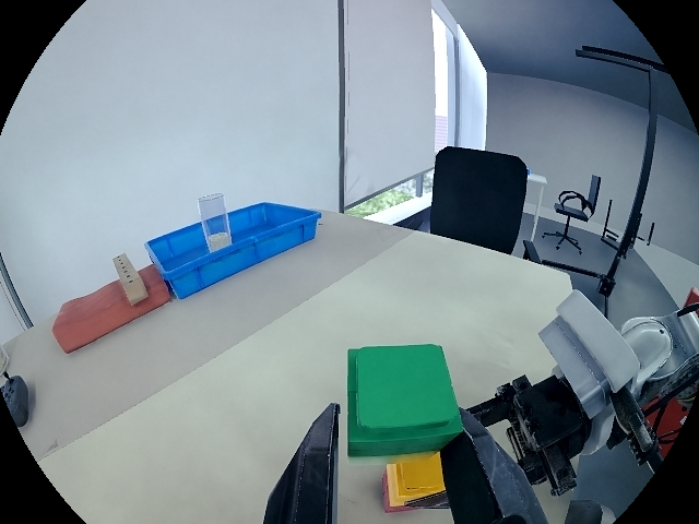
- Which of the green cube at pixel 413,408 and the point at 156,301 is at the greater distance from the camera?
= point at 156,301
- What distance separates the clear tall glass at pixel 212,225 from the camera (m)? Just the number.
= 0.478
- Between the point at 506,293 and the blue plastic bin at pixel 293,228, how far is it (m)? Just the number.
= 0.427
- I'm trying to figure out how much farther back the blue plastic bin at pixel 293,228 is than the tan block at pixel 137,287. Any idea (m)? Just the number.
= 0.238
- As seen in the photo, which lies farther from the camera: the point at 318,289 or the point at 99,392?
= point at 318,289
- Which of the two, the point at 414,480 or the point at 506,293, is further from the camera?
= point at 506,293
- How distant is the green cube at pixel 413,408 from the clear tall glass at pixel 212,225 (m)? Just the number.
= 0.531
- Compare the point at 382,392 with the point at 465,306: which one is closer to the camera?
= point at 382,392
